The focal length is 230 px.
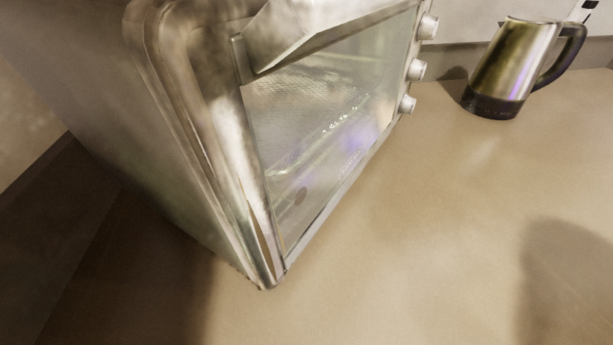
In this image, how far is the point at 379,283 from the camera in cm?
26.7

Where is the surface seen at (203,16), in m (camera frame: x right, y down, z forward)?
(-0.037, -0.057, 0.089)

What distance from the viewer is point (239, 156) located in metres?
0.13

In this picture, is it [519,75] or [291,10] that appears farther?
[519,75]

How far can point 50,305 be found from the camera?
0.27 m

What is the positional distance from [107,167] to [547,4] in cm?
110.1

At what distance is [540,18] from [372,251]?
57.7 cm

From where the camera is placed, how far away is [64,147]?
12.78 inches

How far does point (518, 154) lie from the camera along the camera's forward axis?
42.4 cm

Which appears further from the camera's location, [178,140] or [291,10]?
[178,140]

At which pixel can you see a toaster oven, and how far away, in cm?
(197, 72), 9.6 cm

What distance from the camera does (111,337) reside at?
9.92 inches

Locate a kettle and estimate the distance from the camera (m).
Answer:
[491,77], 0.484 m

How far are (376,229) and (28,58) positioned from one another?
37.5 centimetres

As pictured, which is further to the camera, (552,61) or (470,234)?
(552,61)

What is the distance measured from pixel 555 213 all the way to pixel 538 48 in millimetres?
340

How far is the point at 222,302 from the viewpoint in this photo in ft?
0.88

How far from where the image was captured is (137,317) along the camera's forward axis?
10.38 inches

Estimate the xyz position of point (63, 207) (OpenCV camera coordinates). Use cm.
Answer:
(-29.0, 4.4, 30.9)
